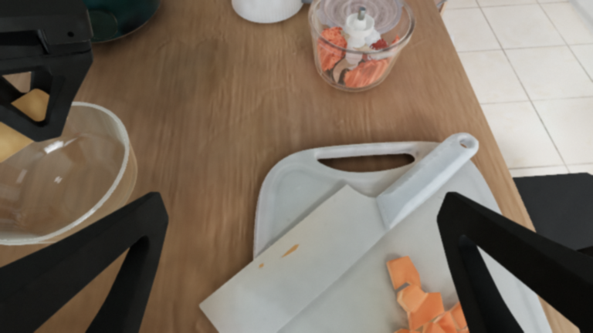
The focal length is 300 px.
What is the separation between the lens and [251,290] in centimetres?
21.8

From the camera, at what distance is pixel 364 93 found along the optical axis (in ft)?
1.09

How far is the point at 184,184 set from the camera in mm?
285

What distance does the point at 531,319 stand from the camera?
212 mm

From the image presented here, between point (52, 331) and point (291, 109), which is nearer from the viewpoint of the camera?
point (52, 331)

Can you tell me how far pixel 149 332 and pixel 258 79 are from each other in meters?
0.26

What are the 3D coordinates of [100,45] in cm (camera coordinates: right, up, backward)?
(-24.5, 15.2, -37.6)

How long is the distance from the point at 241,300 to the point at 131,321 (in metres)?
0.14

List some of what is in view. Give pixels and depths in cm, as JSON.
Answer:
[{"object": "food processor blade", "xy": [359, 28], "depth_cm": 29.3}, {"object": "cleaver knife", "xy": [266, 293], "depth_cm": 21.8}, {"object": "orange block", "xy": [396, 270], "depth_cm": 22.2}]

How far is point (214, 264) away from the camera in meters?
0.25

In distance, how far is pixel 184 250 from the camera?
256 millimetres

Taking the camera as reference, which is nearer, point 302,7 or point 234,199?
point 234,199

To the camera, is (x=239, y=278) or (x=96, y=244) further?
(x=239, y=278)

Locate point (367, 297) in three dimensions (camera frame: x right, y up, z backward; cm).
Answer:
(5.2, -9.6, -22.1)

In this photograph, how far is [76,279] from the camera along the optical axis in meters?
0.07

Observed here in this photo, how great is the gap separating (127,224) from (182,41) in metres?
0.35

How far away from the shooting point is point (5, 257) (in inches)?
10.10

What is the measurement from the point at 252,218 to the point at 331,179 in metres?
0.08
